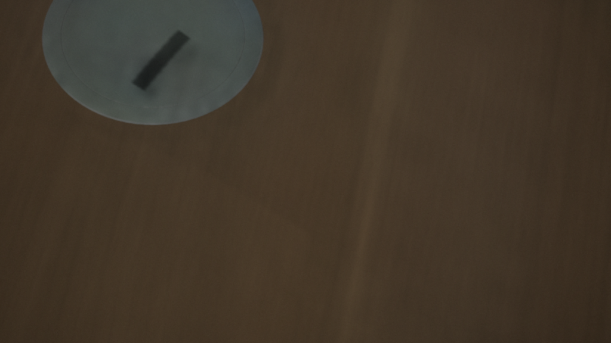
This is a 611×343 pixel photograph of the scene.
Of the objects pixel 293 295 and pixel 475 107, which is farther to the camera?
pixel 475 107

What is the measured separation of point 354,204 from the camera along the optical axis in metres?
0.467

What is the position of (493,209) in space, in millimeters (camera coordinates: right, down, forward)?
(59, 12, 470)

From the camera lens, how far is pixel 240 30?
0.501m

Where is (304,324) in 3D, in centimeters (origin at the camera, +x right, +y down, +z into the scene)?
(0.0, 4.5, 44.3)

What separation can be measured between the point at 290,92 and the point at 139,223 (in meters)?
0.069

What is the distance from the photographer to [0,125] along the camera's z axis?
47.5 centimetres

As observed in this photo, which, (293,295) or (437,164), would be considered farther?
(437,164)

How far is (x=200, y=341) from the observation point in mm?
438

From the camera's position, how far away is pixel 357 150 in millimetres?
479

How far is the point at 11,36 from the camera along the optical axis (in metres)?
0.494

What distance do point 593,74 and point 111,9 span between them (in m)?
0.163

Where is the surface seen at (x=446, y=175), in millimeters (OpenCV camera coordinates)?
(45, 1, 476)

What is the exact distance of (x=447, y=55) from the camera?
19.78 inches

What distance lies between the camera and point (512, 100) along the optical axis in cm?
49.4

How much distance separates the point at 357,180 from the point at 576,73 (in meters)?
0.088

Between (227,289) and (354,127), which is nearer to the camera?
(227,289)

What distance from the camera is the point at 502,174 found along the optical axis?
0.477 metres

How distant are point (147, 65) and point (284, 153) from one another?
5.6 centimetres

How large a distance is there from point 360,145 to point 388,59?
0.037 metres

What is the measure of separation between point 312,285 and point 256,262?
1.9 centimetres
